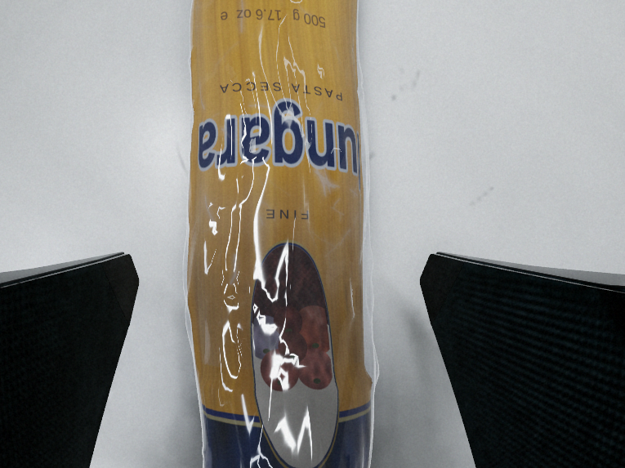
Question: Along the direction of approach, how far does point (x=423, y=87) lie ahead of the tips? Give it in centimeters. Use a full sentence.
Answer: The approach-axis offset between the TCP and point (x=423, y=87) is 8.2 cm.

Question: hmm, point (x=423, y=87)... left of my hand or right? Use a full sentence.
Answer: Point (x=423, y=87) lies to the gripper's right.

